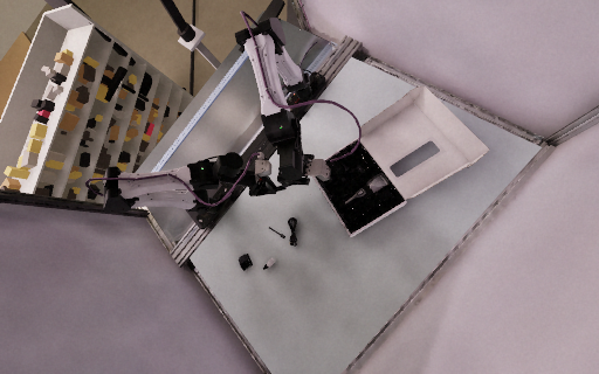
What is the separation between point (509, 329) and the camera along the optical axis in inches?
12.34

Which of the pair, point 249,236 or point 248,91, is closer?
point 249,236

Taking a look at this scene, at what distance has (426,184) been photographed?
0.717 m

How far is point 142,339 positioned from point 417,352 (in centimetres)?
72.3

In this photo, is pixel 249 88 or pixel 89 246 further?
pixel 249 88

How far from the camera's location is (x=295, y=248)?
0.876 m

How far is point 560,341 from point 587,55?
1.971 feet

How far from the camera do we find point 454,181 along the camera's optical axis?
749 mm

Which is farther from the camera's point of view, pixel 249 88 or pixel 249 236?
pixel 249 88

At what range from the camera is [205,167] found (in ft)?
2.336

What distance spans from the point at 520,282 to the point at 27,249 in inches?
45.38

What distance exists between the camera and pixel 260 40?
0.540 meters

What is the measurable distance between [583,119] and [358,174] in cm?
56.7

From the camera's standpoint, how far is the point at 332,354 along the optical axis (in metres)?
0.759

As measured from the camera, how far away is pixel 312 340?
78.7 cm

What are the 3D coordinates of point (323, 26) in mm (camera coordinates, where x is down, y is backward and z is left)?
(-728, -1063, -109)

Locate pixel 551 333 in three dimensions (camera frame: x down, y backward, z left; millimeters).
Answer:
(159, -254, -273)
